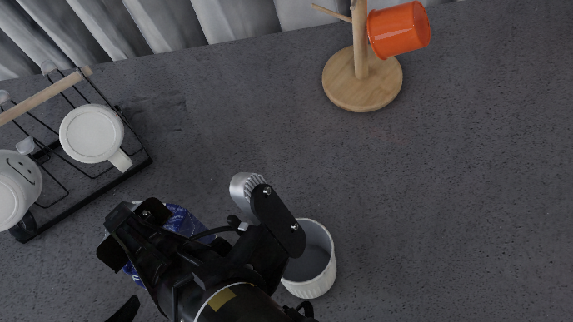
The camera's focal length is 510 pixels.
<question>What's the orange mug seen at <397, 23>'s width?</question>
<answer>6.6 cm.</answer>
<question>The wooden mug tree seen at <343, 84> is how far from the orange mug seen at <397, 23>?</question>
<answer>16.7 cm.</answer>
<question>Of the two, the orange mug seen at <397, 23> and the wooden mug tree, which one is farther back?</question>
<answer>The wooden mug tree.</answer>
